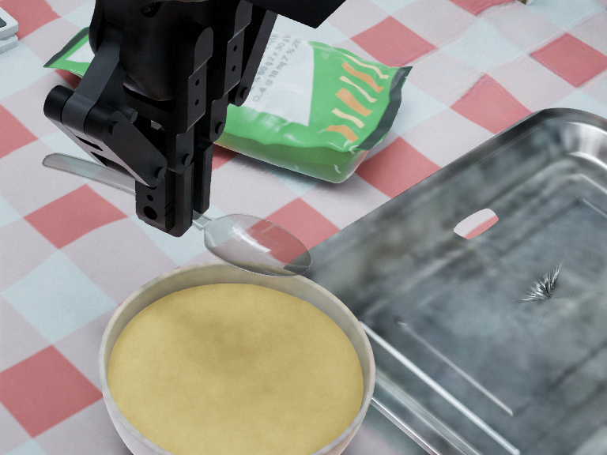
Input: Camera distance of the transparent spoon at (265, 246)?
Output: 0.559 metres
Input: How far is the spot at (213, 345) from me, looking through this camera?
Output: 0.597 metres
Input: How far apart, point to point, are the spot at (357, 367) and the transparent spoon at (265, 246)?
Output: 0.075 metres
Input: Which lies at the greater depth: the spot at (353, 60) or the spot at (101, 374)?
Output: the spot at (353, 60)
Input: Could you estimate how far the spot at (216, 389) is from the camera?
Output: 0.580 metres
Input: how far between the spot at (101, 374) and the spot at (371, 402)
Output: 0.125 metres
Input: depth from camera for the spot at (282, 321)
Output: 0.612 metres
